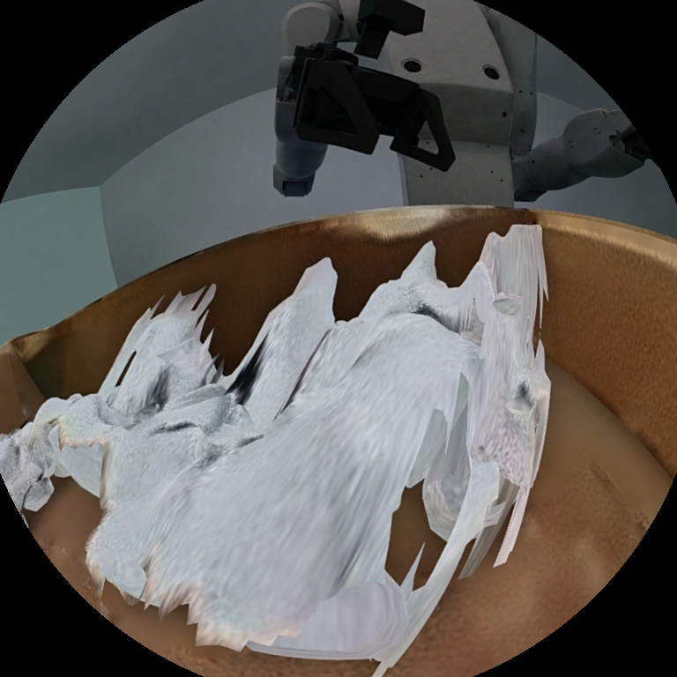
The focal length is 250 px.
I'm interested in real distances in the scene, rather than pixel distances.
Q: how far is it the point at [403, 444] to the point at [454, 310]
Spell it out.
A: four centimetres
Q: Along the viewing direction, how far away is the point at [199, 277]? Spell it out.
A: ten centimetres
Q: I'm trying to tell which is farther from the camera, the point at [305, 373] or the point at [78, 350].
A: the point at [78, 350]
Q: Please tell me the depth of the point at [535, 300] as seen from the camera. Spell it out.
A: seven centimetres
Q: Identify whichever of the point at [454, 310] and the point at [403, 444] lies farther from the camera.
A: the point at [454, 310]
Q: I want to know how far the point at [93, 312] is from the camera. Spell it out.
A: ten centimetres
